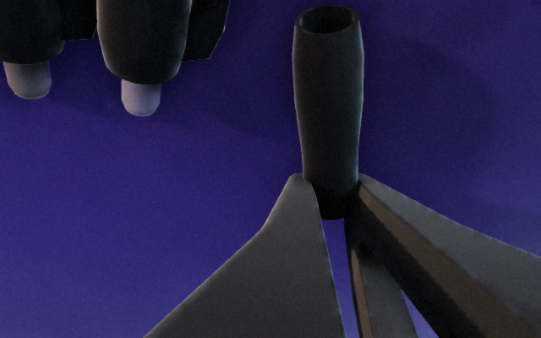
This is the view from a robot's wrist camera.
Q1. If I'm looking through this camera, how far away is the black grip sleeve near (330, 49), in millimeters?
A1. Estimated at 51 mm.

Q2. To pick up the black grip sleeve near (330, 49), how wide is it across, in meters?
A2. That'd be about 0.010 m.

